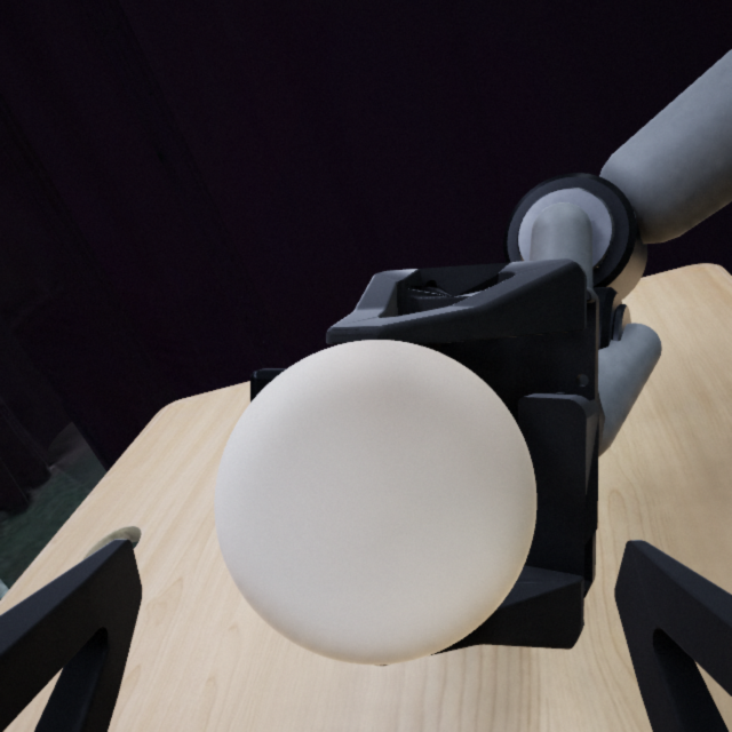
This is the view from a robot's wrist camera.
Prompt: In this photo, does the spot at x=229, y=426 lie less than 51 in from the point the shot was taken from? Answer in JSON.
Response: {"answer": true}

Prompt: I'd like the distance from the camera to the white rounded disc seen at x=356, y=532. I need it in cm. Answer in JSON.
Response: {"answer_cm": 11.5}

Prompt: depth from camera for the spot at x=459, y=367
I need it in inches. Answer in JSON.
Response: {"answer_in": 4.7}

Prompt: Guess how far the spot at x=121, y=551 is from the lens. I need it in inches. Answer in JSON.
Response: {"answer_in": 4.1}

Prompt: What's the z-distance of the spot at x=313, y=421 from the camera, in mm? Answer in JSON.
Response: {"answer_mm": 114}

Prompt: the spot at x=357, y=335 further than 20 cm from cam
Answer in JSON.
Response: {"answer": false}

